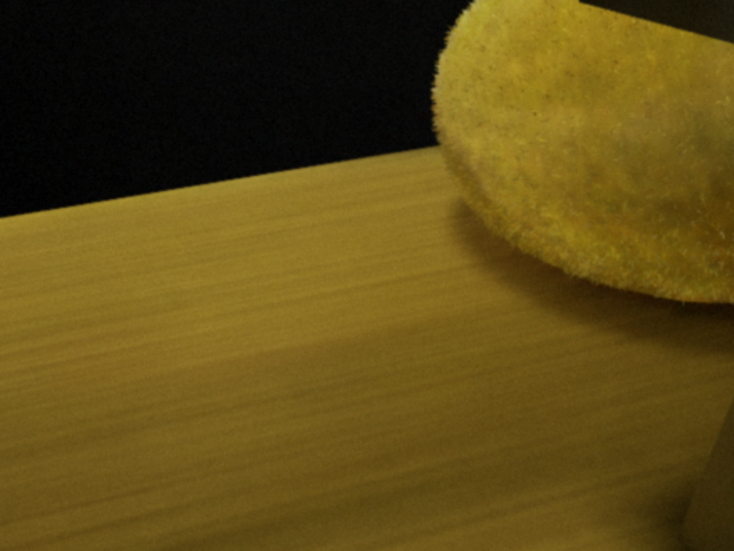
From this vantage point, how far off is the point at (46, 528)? 198 millimeters.
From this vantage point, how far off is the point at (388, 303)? 274 millimeters.
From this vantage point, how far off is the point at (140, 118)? 698 millimeters.
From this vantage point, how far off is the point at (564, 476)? 192 millimeters.
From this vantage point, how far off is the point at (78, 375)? 256 millimeters.
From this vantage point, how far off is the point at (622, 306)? 256 millimeters.
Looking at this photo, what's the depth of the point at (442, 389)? 228 millimeters.
